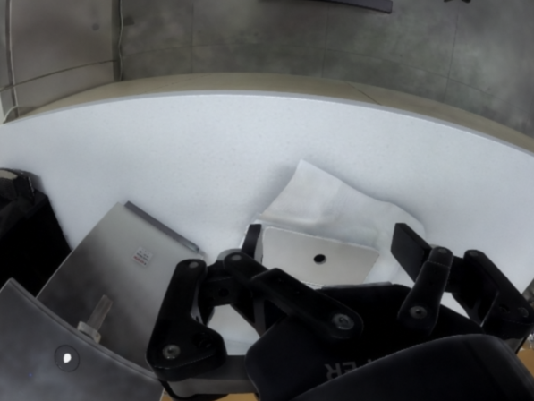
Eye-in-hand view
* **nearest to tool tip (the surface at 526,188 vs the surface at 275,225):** the surface at 275,225
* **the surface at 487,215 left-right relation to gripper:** right
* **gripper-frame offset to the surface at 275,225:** left 3.7 centimetres, then down 7.8 centimetres, then forward 18.5 centimetres
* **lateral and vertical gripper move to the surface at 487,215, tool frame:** right 32.0 centimetres, then down 5.5 centimetres
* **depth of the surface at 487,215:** 34.5 centimetres
